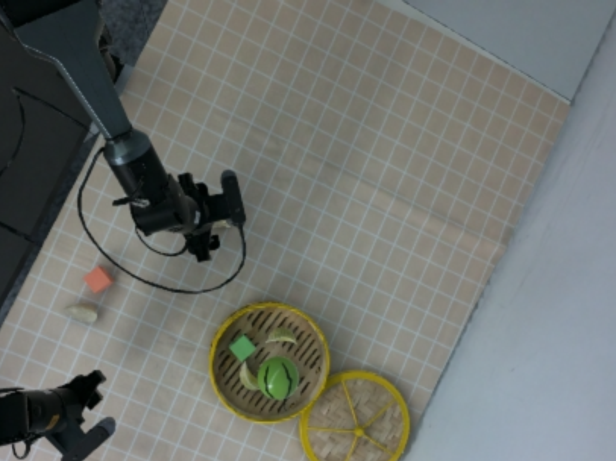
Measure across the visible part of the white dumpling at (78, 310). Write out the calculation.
True size ≈ 5.8 cm
Opposite edges: (63, 308), (96, 314)
Apparent size = √((96 − 63)² + (314 − 308)²) = 34 px
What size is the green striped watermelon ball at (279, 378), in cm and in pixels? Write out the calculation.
True size ≈ 7.0 cm
Opposite edges: (264, 363), (292, 392)
Apparent size = √((292 − 264)² + (392 − 363)²) = 40 px
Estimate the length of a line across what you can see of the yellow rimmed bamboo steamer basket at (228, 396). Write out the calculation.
True size ≈ 22.3 cm
Opposite edges: (269, 302), (269, 423)
Apparent size = 423 − 302 = 121 px
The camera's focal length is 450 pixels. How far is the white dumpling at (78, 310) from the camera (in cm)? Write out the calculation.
Distance = focal length × true size / apparent size = 450 × 5.8 / 34 = 76.8 cm
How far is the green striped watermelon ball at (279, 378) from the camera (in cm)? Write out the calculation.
Distance = focal length × true size / apparent size = 450 × 7.0 / 40 = 78.8 cm
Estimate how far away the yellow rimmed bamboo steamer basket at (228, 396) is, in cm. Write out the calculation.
Distance = focal length × true size / apparent size = 450 × 22.3 / 121 = 82.9 cm
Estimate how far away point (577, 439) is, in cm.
57.8
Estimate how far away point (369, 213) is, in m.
0.895
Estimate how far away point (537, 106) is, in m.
0.930
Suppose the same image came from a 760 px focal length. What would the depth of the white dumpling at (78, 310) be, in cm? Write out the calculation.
Distance = focal length × true size / apparent size = 760 × 5.8 / 34 = 129.6 cm
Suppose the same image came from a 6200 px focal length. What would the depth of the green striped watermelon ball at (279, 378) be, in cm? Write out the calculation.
Distance = focal length × true size / apparent size = 6200 × 7.0 / 40 = 1085.0 cm
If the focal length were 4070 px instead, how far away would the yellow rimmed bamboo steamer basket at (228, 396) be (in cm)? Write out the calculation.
Distance = focal length × true size / apparent size = 4070 × 22.3 / 121 = 750.1 cm
